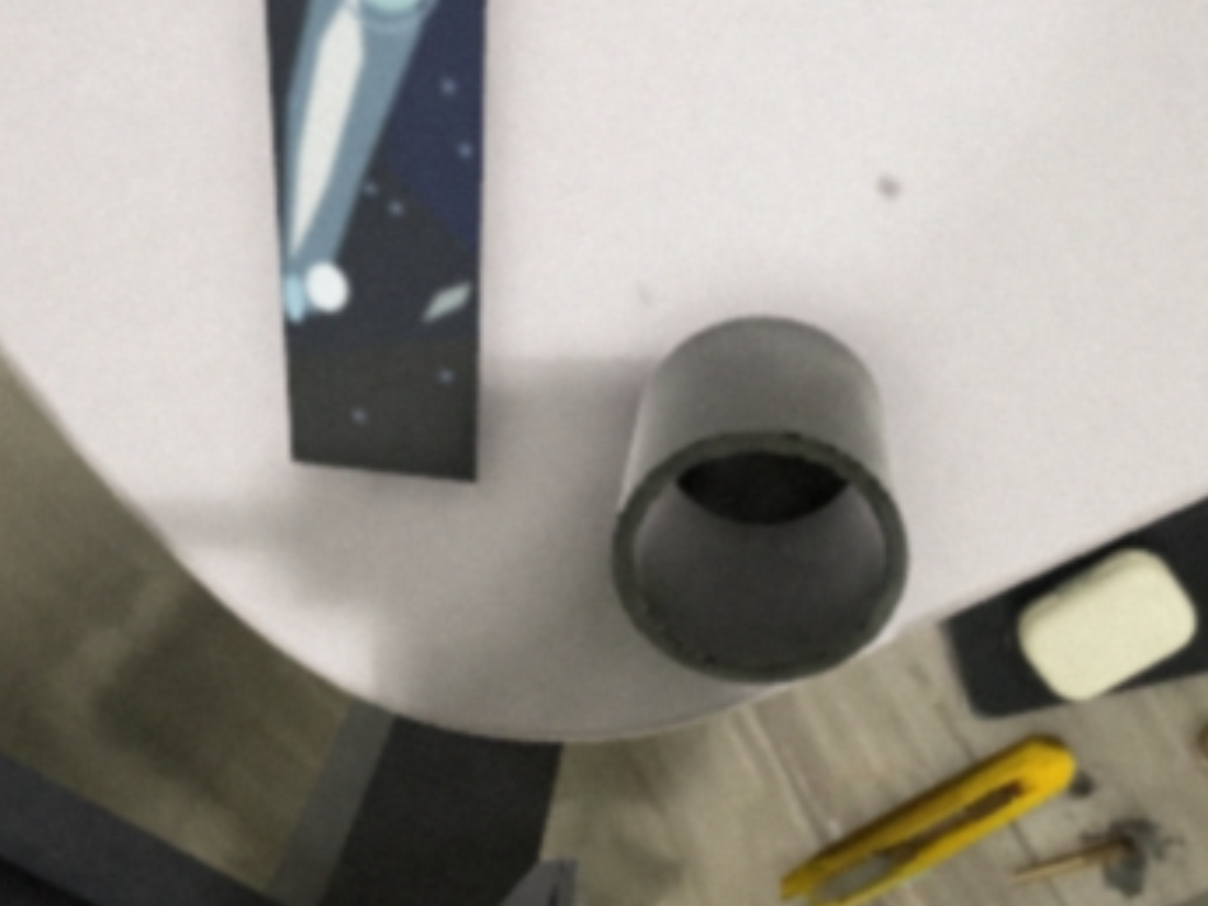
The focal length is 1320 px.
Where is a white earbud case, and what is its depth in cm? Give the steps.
Position in the image: (1125, 610)
Endpoints: (1033, 667), (1176, 584)
Span in pixels = √((1176 − 1033)² + (667 − 584)²) = 165 px
Real span ≈ 5.9 cm
Distance from the camera = focal length × real span / span in pixels = 1320 × 5.9 / 165 = 47.2 cm
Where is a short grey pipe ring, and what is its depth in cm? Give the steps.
Position in the image: (803, 592)
Endpoints: (761, 315), (761, 685)
Span in pixels = 685 − 315 = 370 px
Real span ≈ 4.7 cm
Distance from the camera = focal length × real span / span in pixels = 1320 × 4.7 / 370 = 16.8 cm
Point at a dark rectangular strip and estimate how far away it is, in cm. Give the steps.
Position in the image: (404, 155)
Endpoints: (273, 171), (483, 175)
Span in pixels = √((483 − 273)² + (175 − 171)²) = 210 px
Real span ≈ 2.5 cm
Distance from the camera = focal length × real span / span in pixels = 1320 × 2.5 / 210 = 15.7 cm
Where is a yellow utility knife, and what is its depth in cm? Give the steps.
Position in the image: (1024, 788)
Endpoints: (805, 895), (1071, 748)
Span in pixels = √((1071 − 805)² + (895 − 748)²) = 304 px
Real span ≈ 13.0 cm
Distance from the camera = focal length × real span / span in pixels = 1320 × 13.0 / 304 = 56.4 cm
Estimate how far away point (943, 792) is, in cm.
53.1
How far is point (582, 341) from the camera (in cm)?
17.2
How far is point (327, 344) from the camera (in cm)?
16.9
